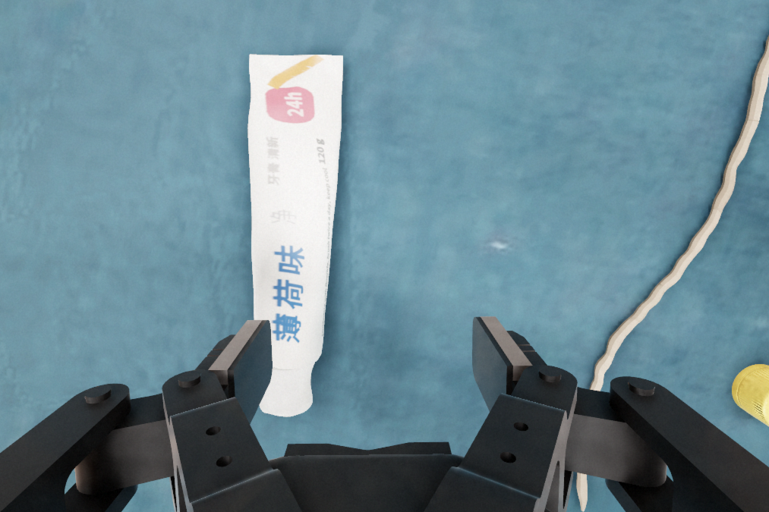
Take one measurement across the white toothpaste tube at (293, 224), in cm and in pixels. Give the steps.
True size ≈ 16.0 cm
Edges: (291, 369), (296, 55)
Size in the image = sqrt((296 - 291)^2 + (369 - 55)^2) = 314 px
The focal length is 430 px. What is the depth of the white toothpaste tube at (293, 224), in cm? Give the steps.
Depth = focal length * true size / size in the image = 430 * 16.0 / 314 = 21.9 cm
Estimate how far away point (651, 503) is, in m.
0.089
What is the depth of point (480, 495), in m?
0.058
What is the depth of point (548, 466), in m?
0.066
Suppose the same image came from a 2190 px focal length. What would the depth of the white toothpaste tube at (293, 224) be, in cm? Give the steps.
Depth = focal length * true size / size in the image = 2190 * 16.0 / 314 = 111.6 cm
